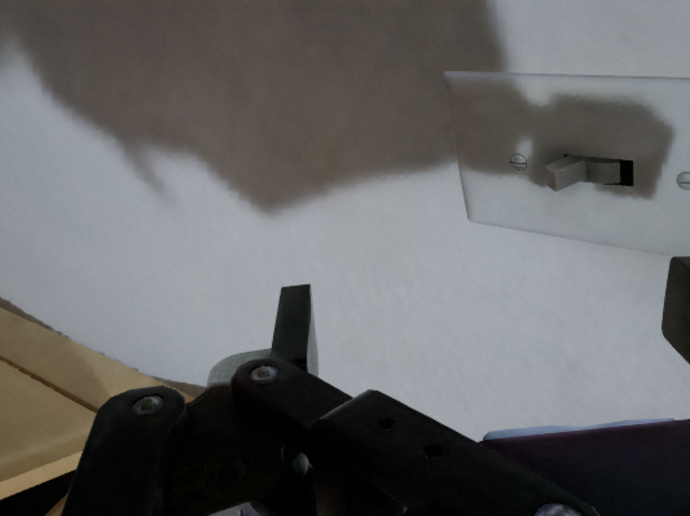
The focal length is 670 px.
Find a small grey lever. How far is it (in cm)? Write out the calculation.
Position in the image: (565, 175)
Endpoints: (545, 175), (620, 165)
Size in the image = √((620 − 545)² + (175 − 165)²) = 76 px
Actual size ≈ 2.5 cm
Distance from the camera = focal length × actual size ÷ size in the image = 670 × 2.5 ÷ 76 = 22.0 cm
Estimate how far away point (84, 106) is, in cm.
42.0
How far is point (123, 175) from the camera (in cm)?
44.7
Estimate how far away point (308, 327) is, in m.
0.135
